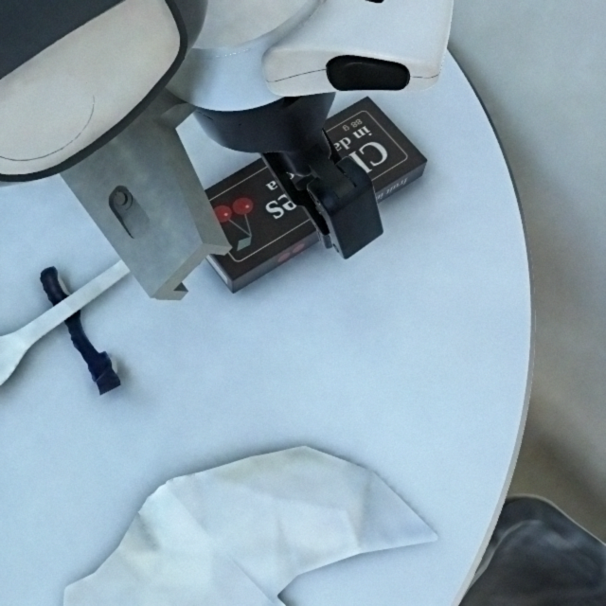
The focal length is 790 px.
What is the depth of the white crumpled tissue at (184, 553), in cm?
41.4
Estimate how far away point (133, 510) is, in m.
0.429
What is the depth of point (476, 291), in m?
0.495
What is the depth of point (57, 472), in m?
0.435
